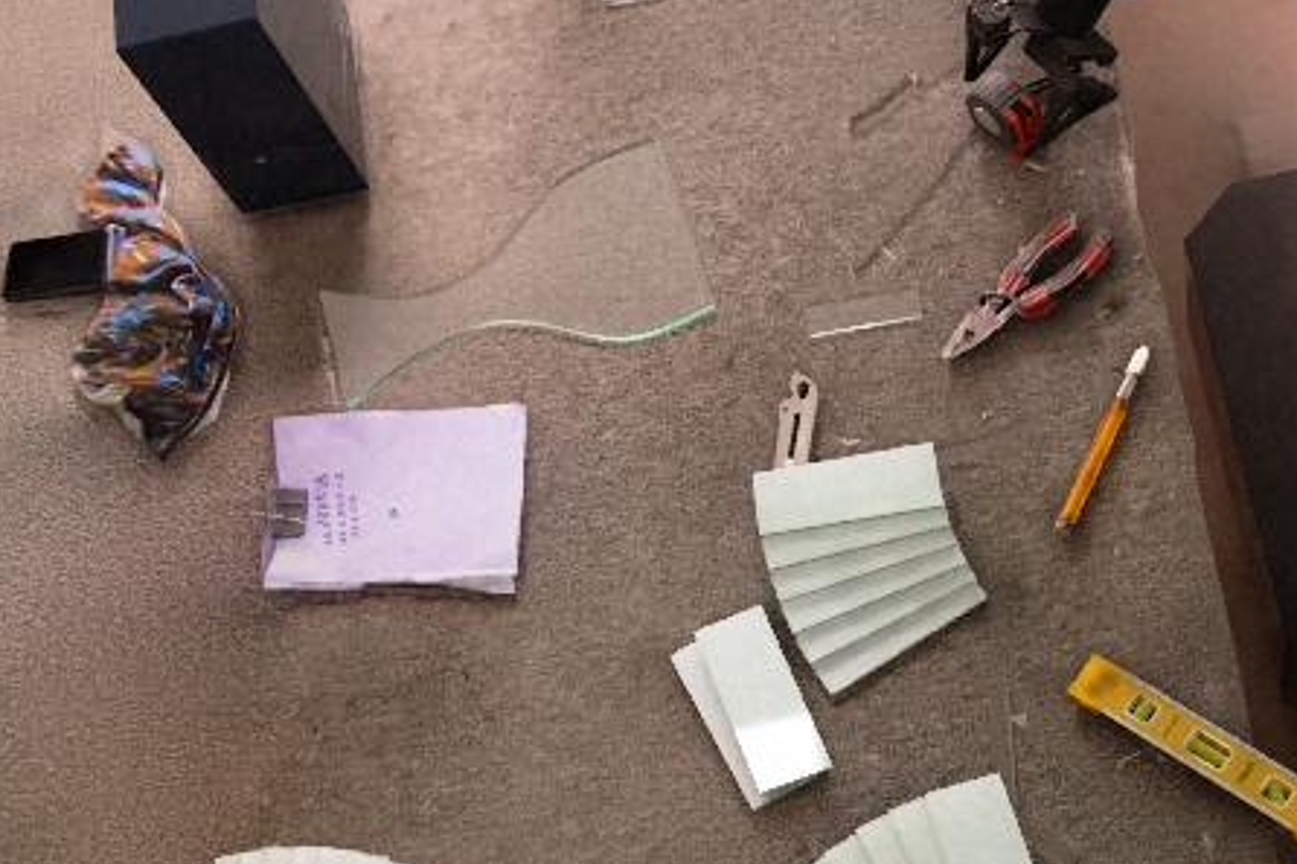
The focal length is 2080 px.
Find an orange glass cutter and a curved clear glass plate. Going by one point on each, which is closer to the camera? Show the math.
Orange glass cutter: at (1141, 353), depth ~ 177.4 cm
Curved clear glass plate: at (588, 269), depth ~ 200.8 cm
Compare the depths: 177.4 < 200.8
Closer: orange glass cutter
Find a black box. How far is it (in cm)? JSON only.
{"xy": [283, 88], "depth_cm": 198.9}
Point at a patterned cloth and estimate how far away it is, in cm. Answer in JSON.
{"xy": [149, 315], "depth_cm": 213.7}
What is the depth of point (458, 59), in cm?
218.5
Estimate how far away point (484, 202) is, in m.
2.092
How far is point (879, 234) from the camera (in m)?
1.923
